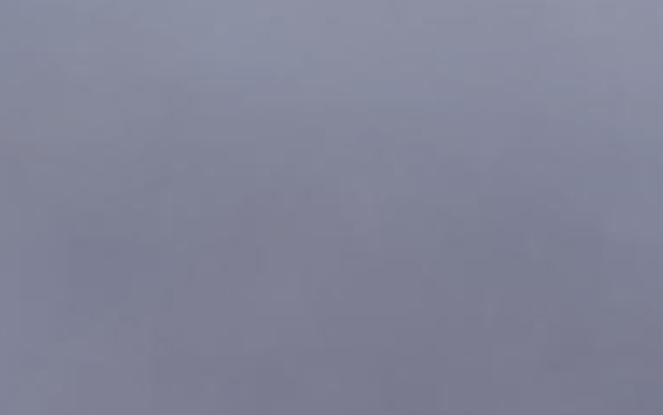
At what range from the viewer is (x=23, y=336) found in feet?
1.225

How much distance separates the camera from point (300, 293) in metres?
0.385

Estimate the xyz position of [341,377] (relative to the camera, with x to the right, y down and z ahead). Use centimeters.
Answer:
(0.3, 4.4, 37.5)

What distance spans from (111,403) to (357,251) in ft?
0.253

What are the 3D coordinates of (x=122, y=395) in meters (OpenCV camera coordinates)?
(-0.053, 0.048, 0.368)

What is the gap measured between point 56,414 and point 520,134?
15.0 centimetres

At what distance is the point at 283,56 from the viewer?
1.374 ft

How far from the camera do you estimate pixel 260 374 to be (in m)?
0.374

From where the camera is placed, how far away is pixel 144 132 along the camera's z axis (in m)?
0.404

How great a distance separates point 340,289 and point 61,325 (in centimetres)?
7.3

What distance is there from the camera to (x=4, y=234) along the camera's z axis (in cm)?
38.6

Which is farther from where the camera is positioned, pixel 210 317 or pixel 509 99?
pixel 509 99

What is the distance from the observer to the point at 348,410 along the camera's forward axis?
371 mm

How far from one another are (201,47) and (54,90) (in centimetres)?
4.4

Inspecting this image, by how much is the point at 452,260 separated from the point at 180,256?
73mm

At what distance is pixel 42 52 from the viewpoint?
413 mm

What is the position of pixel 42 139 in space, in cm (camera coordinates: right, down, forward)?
(-7.9, -1.9, 40.0)

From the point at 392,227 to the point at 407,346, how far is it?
0.114 ft

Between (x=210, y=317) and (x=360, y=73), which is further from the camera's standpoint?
(x=360, y=73)

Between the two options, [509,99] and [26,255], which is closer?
[26,255]

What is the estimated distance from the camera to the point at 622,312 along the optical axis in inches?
15.35
